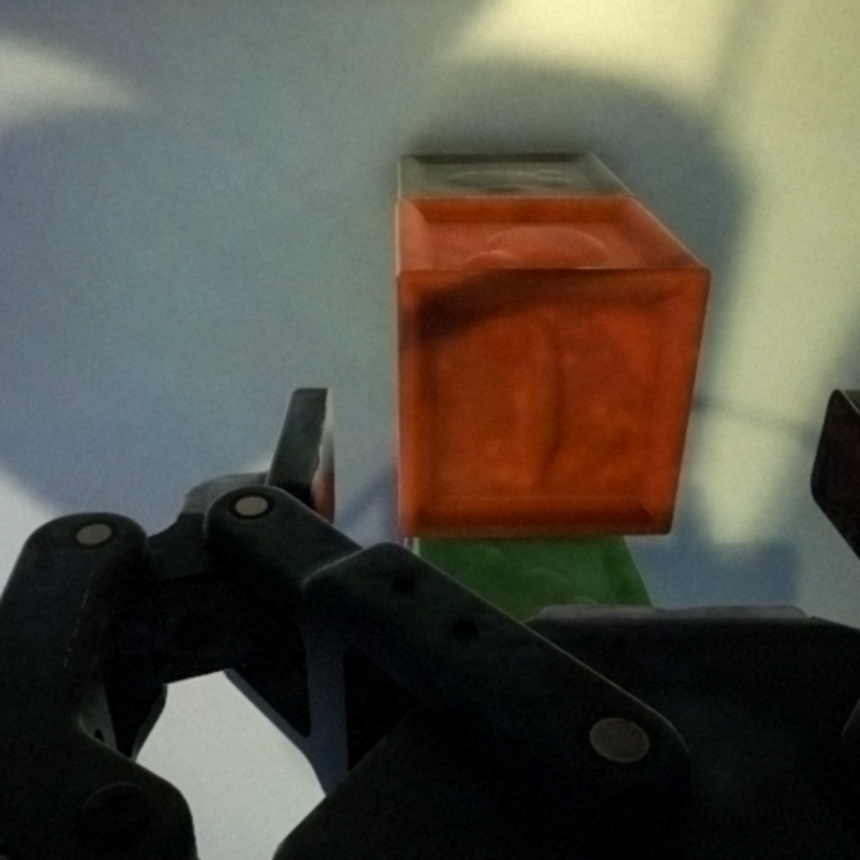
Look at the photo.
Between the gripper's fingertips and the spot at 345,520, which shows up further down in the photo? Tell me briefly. In the photo, the spot at 345,520 appears further down.
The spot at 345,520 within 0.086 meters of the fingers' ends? Nope
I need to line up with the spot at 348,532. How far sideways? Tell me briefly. 0.05 meters left or so.
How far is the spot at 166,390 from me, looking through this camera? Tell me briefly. It's roughly 0.28 meters from the lens.
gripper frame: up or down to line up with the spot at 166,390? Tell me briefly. Move the gripper down.
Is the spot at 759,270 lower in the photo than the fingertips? Nope.
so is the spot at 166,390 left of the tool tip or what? Yep
